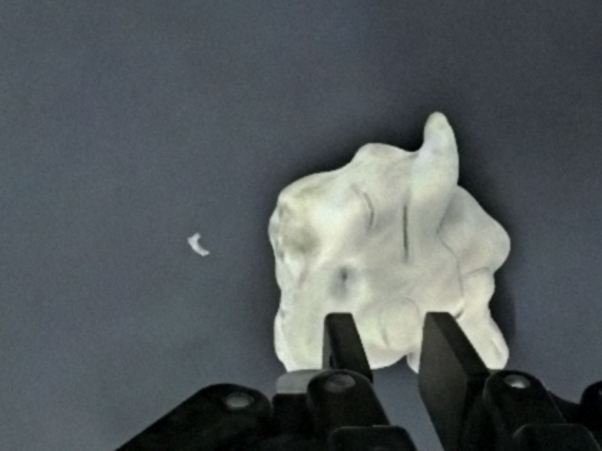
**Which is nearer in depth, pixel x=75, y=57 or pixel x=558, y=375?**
pixel x=75, y=57

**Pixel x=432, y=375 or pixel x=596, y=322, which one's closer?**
pixel x=432, y=375

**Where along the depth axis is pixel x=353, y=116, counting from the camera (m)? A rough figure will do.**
0.20 metres

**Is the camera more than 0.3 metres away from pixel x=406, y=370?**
no

